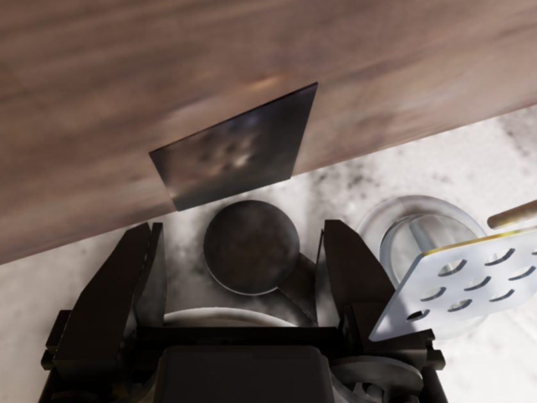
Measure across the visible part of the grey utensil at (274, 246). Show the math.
Physical span ≈ 3.2 cm
Opposite edges: (255, 295), (287, 216)
Span in the image = √((287 - 255)² + (295 - 216)²) = 85 px
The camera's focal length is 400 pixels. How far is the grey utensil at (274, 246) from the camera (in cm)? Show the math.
Distance = focal length · physical span / span in the image = 400 · 3.2 / 85 = 15.1 cm
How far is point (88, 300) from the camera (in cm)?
10.2
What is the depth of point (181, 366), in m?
0.065
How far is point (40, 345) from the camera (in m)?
0.142
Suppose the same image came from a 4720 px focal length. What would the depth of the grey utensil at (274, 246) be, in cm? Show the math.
Distance = focal length · physical span / span in the image = 4720 · 3.2 / 85 = 177.7 cm
